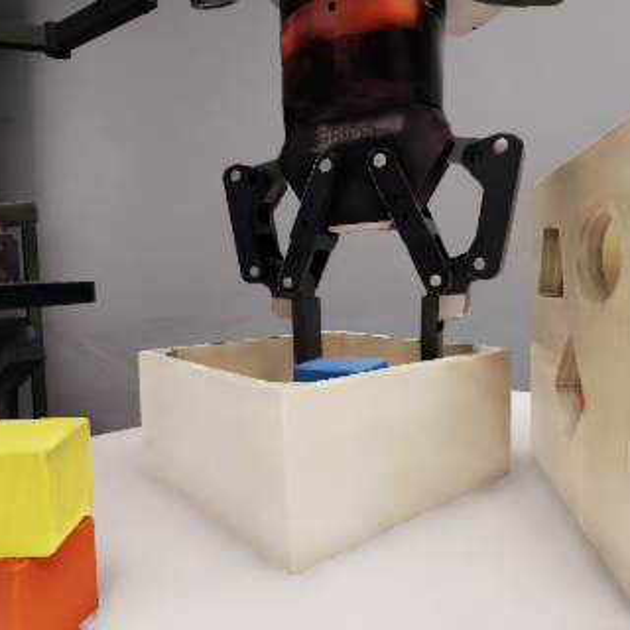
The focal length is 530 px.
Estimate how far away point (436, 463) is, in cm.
21.5
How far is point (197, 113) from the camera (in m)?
1.96
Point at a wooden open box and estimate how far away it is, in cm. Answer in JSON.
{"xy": [333, 436], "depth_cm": 17.9}
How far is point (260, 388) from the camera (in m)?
0.18
